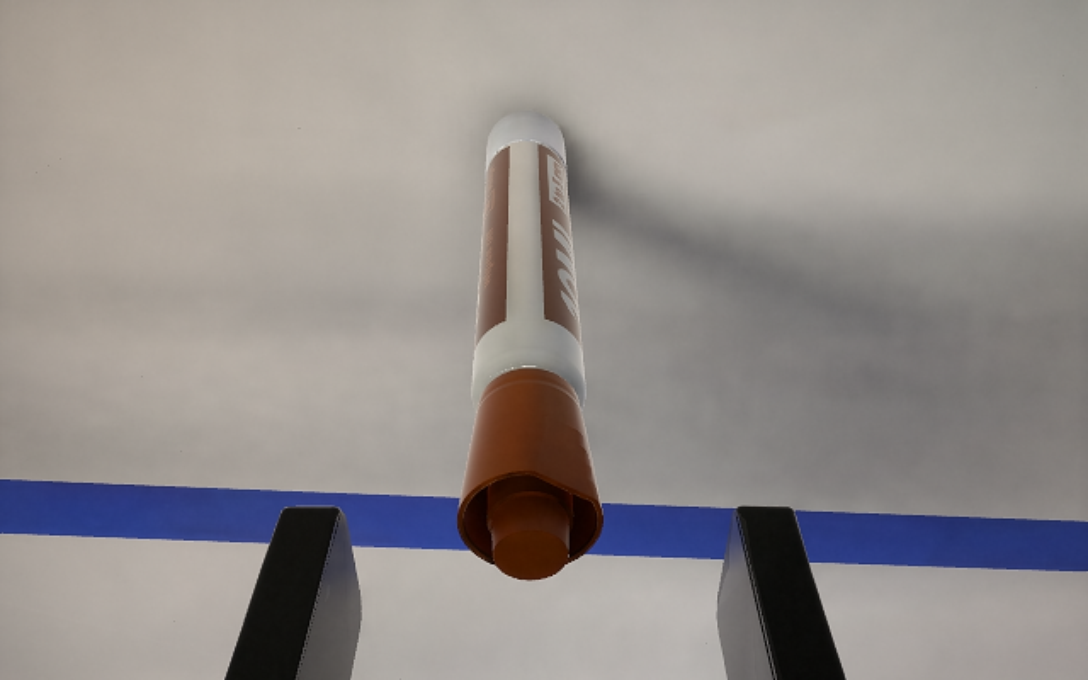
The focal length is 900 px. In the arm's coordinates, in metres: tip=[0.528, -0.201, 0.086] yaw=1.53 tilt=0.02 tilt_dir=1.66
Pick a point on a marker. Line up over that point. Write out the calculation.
Marker: pixel (527, 322)
Spot straight below the gripper: (537, 479)
Offset right in the image ≈ 0.000 m
Offset up in the image ≈ 0.011 m
Image right, in the arm's axes = (cos(yaw), sin(yaw)) = (cos(1.53), sin(1.53)) = (0.041, 0.999)
Image up, in the arm's axes = (-sin(yaw), cos(yaw)) = (-0.999, 0.041)
Move = offset right · image right + offset up · image up = 0.000 · (0.041, 0.999) + 0.011 · (-0.999, 0.041) = (-0.011, 0.000) m
Goal = tip + move = (0.528, -0.201) + (-0.011, 0.000) = (0.517, -0.201) m
Distance to move = √((-0.011)² + 0.000²) = 0.011 m
Lined up before the move (within 0.02 m)? 0.011 < 0.02, so yes
